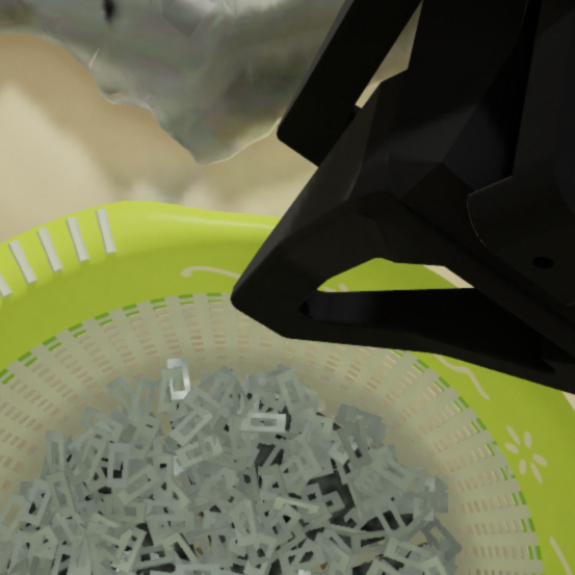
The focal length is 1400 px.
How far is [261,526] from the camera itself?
0.319 metres

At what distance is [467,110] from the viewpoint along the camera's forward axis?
0.559ft

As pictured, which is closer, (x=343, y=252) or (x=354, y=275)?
(x=343, y=252)

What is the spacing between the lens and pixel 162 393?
1.049 feet

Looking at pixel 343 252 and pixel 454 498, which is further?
pixel 454 498

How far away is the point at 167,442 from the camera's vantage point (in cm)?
32.4

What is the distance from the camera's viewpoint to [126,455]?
1.043 ft

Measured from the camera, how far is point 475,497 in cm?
30.9

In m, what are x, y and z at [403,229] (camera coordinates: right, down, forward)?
(0.015, -0.007, 0.178)

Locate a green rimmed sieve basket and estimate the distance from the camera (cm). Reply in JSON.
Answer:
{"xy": [56, 289], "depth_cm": 26.6}

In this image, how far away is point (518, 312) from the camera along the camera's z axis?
18.9 centimetres

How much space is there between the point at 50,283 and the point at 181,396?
0.066 m

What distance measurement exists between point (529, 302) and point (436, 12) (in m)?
0.040

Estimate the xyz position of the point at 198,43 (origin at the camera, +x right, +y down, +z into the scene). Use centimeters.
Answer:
(-2.1, -5.7, 32.7)

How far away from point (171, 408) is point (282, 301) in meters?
0.092

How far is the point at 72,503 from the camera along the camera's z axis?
1.037 ft

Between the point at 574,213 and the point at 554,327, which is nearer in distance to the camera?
the point at 574,213
